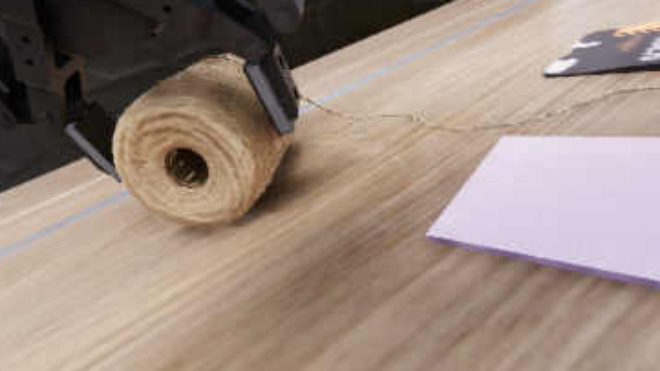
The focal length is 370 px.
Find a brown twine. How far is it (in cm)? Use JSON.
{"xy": [187, 180], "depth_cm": 17.8}
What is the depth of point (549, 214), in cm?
12.1
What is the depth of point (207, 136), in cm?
16.3
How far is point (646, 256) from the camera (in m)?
0.096
